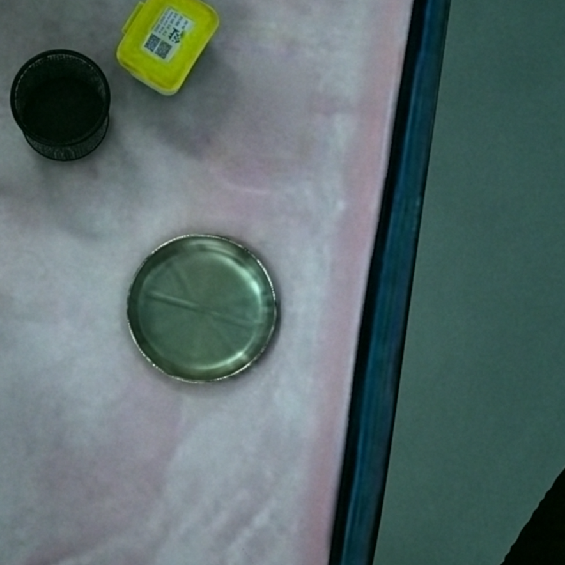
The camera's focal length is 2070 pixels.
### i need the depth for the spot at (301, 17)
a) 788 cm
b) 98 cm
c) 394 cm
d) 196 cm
d

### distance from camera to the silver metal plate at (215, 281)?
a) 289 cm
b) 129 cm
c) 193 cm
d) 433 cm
c

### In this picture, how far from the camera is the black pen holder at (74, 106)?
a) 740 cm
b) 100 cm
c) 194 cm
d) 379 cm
c

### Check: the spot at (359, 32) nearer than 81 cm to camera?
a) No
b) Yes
a

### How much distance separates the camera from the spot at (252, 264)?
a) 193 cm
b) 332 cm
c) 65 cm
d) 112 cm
a

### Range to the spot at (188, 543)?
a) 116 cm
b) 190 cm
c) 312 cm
b

